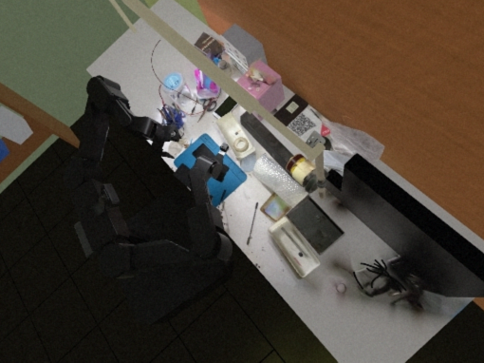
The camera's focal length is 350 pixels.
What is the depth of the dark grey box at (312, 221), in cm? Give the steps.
Actual size ≈ 19.0 cm
Opposite edges: (297, 203), (333, 245)
Size in the image = √((333 - 297)² + (245 - 203)²) = 55 px
Distance from the camera = focal length × actual size / size in the image = 350 × 19.0 / 55 = 120.9 cm
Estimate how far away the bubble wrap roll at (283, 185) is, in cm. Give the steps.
Actual size ≈ 23.2 cm
Opposite edges: (256, 161), (300, 200)
Size in the image = √((300 - 256)² + (200 - 161)²) = 59 px
Distance from the camera = focal length × actual size / size in the image = 350 × 23.2 / 59 = 137.6 cm
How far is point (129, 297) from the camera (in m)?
2.005
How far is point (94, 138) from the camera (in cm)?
140.8
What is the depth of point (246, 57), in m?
1.393
